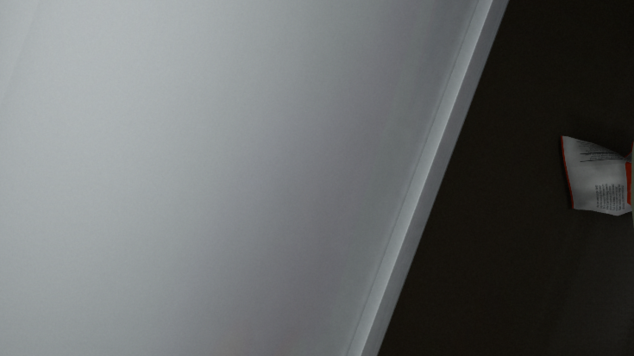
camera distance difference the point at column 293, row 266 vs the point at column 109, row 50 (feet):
1.4
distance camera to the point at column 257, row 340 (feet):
4.8
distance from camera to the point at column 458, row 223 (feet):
7.2
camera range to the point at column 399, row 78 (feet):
5.1
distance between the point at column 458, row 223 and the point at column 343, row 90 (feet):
2.5
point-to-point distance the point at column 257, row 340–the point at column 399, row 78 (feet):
0.7
